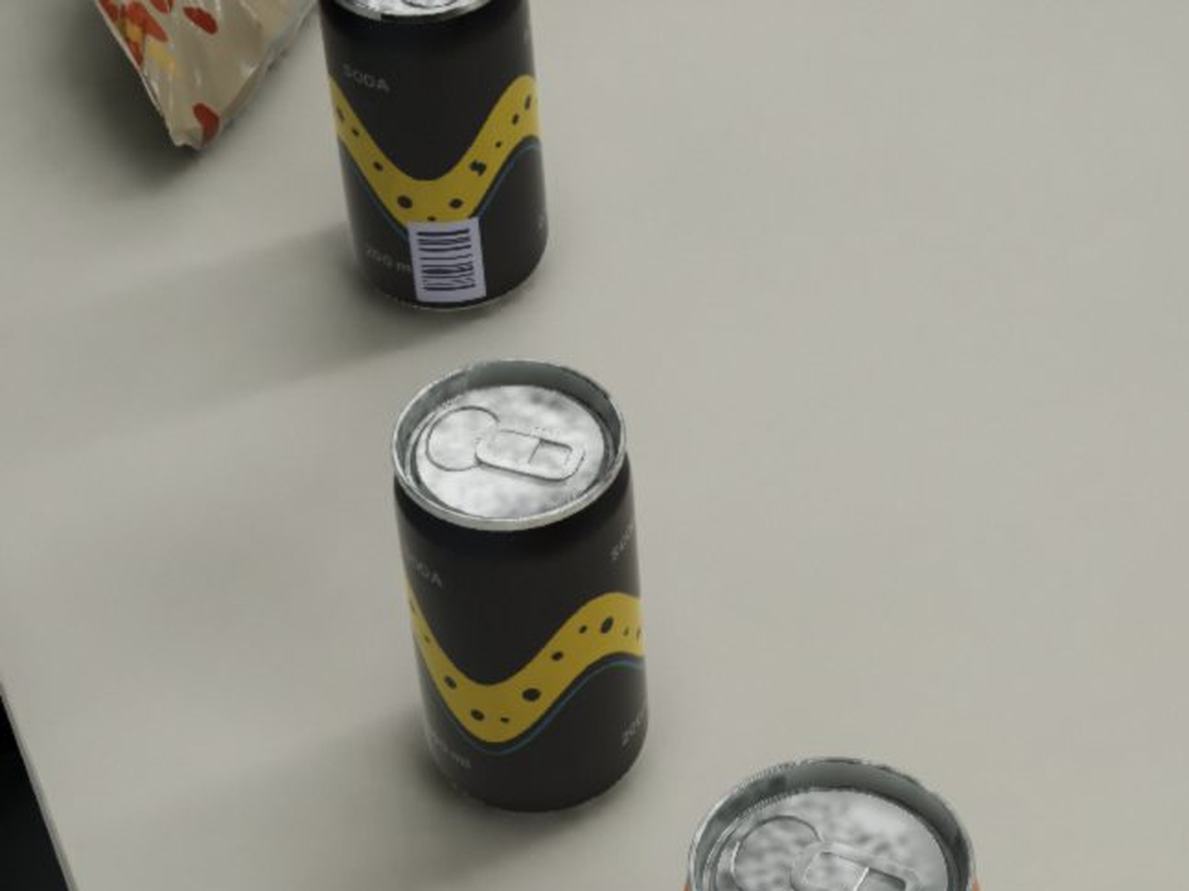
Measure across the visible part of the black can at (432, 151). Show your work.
Actual size ≈ 5.3 cm
Endpoints: (338, 159), (540, 142)
Size in the image = √((540 - 338)² + (159 - 142)²) = 203 px
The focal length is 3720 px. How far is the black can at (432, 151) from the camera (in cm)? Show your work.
Depth = focal length × actual size / size in the image = 3720 × 5.3 / 203 = 97.1 cm
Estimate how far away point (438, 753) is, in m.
0.879
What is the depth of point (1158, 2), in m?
1.077
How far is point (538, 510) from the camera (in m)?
0.812
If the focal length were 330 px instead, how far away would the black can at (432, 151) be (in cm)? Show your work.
Depth = focal length × actual size / size in the image = 330 × 5.3 / 203 = 8.6 cm
